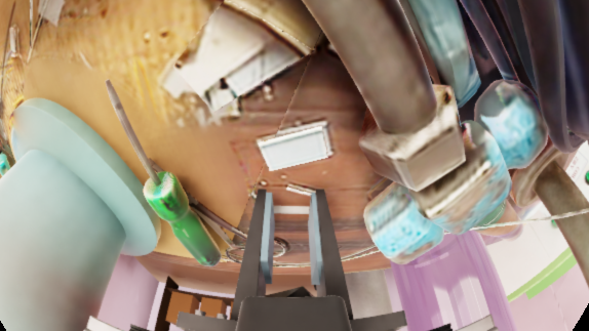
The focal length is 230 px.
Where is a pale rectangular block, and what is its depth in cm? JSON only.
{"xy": [299, 141], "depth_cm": 9.6}
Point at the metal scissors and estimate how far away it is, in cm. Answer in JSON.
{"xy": [214, 221], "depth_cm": 12.8}
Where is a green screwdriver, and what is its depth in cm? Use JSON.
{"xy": [182, 217], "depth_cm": 10.2}
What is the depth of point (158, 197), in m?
0.089
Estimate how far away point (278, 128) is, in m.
0.094
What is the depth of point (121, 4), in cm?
6.1
